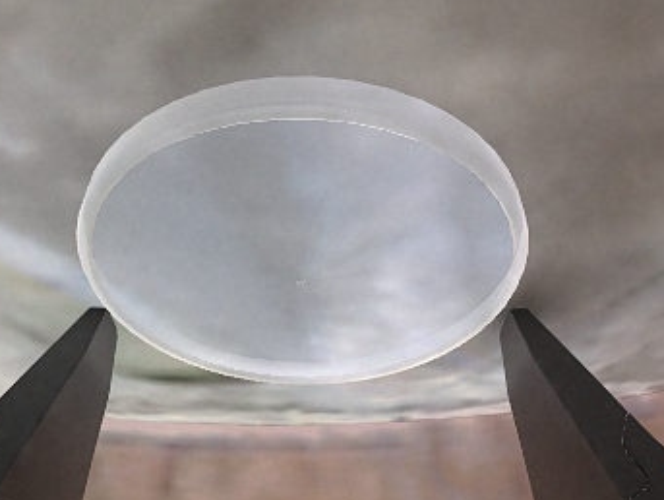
**Which is farther out, the clear lid @ (266, 190) or the point at (531, 425)? Tell me briefly.**
Farther: the point at (531, 425)

**Distance from camera to the point at (612, 493): does it exceed 5.6 cm?**
Yes

**How far away from the viewer does the point at (541, 433) sit, in cm? Tell me briefly.**
Looks like 11.0 cm.

**Camera-to-point at (510, 384) range, in cm? Answer in a sentence.**
The camera is 12.4 cm from the point at (510, 384).

